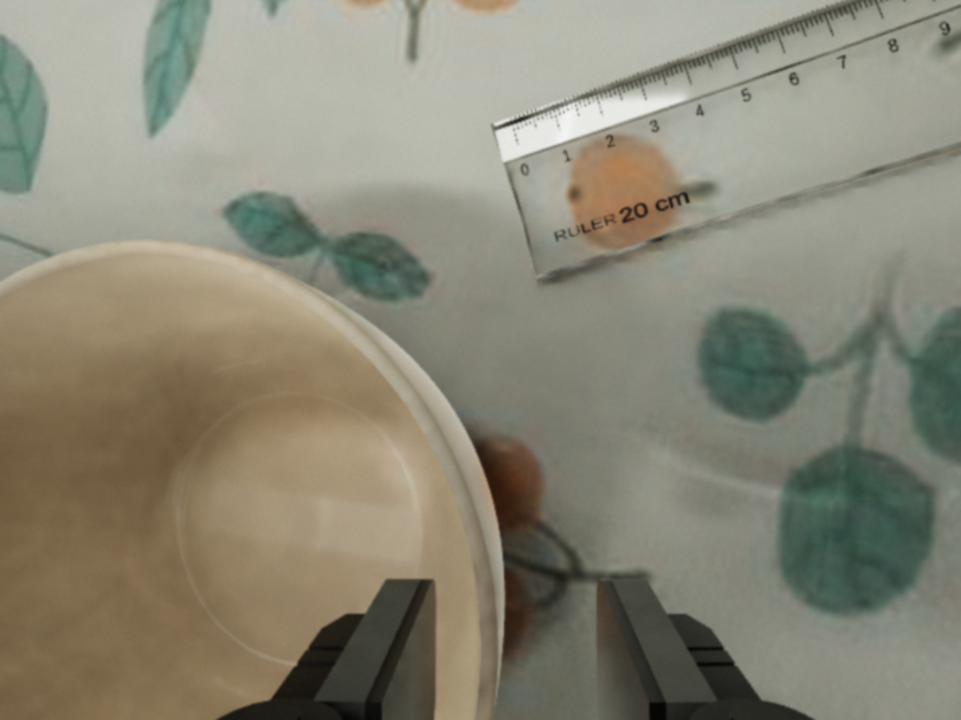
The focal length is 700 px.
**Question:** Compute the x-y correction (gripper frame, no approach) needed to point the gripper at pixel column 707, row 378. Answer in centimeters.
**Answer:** Right by 4.1 cm; up by 3.6 cm

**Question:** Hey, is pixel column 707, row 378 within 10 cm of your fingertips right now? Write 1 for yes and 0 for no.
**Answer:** 1

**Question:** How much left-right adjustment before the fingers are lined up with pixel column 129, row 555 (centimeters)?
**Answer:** Left by 9.0 cm

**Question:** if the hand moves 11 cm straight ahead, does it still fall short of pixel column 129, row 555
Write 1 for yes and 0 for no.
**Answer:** 0

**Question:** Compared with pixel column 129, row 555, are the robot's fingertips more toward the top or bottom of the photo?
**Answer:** Bottom

